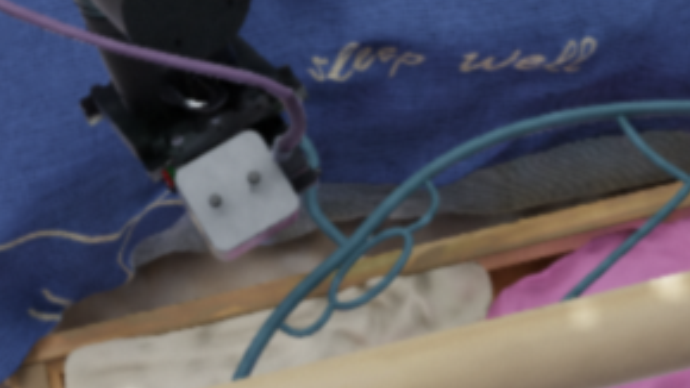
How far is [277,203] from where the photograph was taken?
34.17 inches

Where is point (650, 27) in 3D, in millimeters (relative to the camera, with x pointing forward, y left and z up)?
(1083, -159, 87)

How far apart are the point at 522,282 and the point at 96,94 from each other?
0.314m

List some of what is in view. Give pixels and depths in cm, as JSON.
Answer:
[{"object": "teal plastic clothes hanger", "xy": [688, 108], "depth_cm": 104.4}, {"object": "wooden clothes rack", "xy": [634, 332], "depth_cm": 62.1}]

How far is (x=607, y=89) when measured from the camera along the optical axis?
1.110 m

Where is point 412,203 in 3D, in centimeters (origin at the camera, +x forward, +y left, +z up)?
(118.4, -3.9, -0.5)

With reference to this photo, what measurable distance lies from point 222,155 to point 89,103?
0.124m

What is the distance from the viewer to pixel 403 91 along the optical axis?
1097 mm

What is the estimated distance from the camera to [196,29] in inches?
32.85

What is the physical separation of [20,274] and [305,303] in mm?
159

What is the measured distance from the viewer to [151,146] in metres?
0.914

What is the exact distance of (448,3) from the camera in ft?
3.516

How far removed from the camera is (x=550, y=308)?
0.630m

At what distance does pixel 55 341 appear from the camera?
114.3cm
